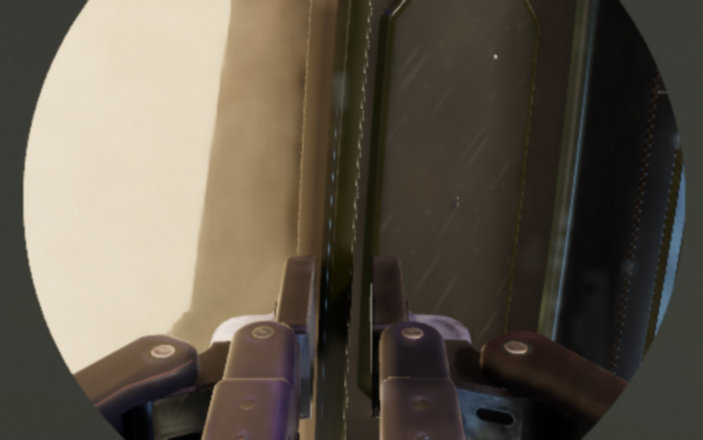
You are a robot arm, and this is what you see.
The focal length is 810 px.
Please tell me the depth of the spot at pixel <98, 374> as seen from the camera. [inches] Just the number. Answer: 5.4
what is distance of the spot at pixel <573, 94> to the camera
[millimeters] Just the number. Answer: 284
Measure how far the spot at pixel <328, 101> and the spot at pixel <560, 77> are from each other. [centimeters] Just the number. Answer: 11.2
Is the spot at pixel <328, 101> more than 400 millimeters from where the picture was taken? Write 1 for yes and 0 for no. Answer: 0
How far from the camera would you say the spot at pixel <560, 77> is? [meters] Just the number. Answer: 0.278
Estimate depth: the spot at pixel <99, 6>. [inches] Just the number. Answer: 6.7
